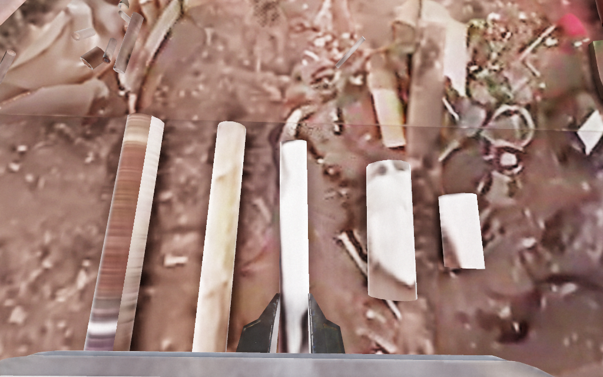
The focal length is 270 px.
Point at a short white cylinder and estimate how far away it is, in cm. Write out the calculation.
Position in the image: (457, 231)
Edge pixels: (457, 193), (464, 267)
Size in the image = √((464 − 457)² + (267 − 193)²) = 74 px
Actual size ≈ 4.3 cm
Depth = focal length × actual size ÷ size in the image = 270 × 4.3 ÷ 74 = 15.7 cm
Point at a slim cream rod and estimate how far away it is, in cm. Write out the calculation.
Position in the image: (223, 170)
Edge pixels: (205, 235), (236, 239)
Size in the image = √((236 − 205)² + (239 − 235)²) = 31 px
Actual size ≈ 1.8 cm
Depth = focal length × actual size ÷ size in the image = 270 × 1.8 ÷ 31 = 15.7 cm
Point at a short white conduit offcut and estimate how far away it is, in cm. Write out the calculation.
Position in the image: (387, 217)
Edge pixels: (388, 159), (392, 300)
Size in the image = √((392 − 388)² + (300 − 159)²) = 141 px
Actual size ≈ 7.8 cm
Depth = focal length × actual size ÷ size in the image = 270 × 7.8 ÷ 141 = 14.9 cm
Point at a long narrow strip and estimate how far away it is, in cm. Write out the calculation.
Position in the image: (288, 341)
Edge pixels: (279, 246), (307, 246)
Size in the image = 307 − 279 = 28 px
Actual size ≈ 1.5 cm
Depth = focal length × actual size ÷ size in the image = 270 × 1.5 ÷ 28 = 14.5 cm
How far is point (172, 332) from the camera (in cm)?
16.2
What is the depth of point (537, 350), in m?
0.159
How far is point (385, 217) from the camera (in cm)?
15.2
